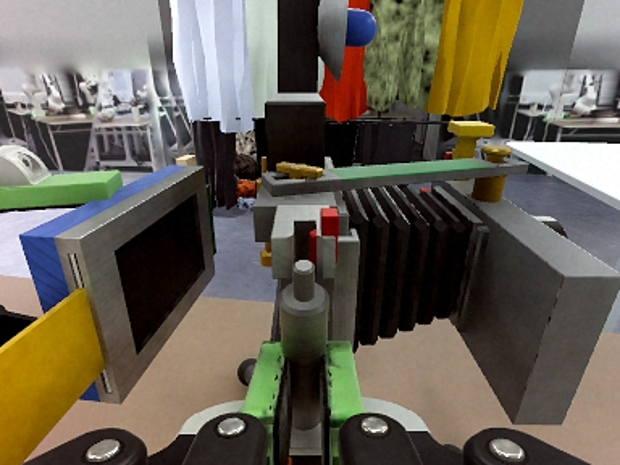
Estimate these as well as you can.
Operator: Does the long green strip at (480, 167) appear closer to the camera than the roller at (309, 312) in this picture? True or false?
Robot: false
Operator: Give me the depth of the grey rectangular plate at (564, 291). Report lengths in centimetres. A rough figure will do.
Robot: About 10 centimetres.
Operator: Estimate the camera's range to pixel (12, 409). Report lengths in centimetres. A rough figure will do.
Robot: Maybe 9 centimetres.
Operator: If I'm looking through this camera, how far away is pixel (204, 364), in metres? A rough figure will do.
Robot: I'd estimate 0.31 metres.
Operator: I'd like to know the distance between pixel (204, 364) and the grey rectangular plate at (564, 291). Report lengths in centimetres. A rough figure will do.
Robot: Somewhere around 28 centimetres.
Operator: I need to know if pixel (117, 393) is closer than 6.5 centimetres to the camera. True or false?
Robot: false
